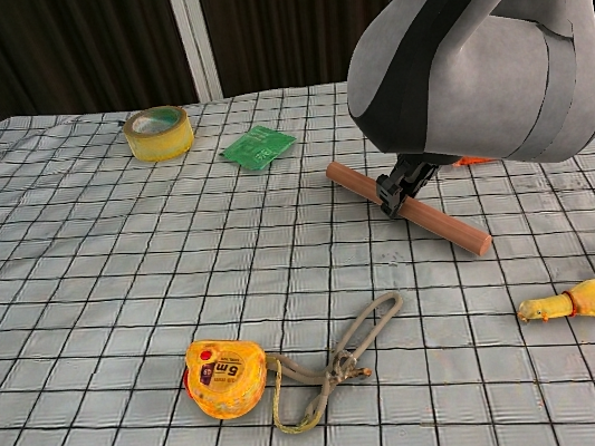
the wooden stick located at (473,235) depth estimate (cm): 53.8
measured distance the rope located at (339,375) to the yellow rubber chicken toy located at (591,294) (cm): 25.3
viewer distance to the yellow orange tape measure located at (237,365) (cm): 44.2
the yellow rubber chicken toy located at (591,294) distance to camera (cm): 45.8
